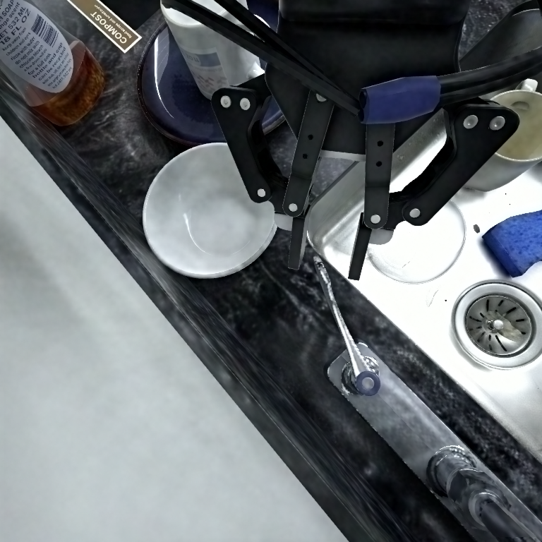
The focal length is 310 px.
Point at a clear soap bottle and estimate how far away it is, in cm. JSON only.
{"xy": [53, 64], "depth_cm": 34.9}
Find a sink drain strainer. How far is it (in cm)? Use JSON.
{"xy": [505, 308], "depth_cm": 43.5}
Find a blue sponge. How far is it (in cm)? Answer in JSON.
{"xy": [521, 231], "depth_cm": 41.2}
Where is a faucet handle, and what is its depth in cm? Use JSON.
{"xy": [371, 382], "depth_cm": 23.4}
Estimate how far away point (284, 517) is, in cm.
14.9
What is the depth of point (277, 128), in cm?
36.5
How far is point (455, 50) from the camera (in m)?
0.120
